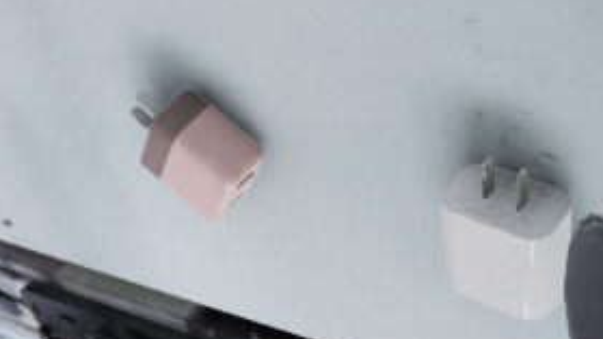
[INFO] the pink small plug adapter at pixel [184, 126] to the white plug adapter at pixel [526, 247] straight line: 16 centimetres
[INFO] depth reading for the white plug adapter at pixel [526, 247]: 38 centimetres
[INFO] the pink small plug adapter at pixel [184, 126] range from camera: 48 centimetres
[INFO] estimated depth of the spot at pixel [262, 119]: 48 centimetres
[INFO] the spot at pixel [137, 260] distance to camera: 64 centimetres
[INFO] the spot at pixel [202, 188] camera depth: 49 centimetres
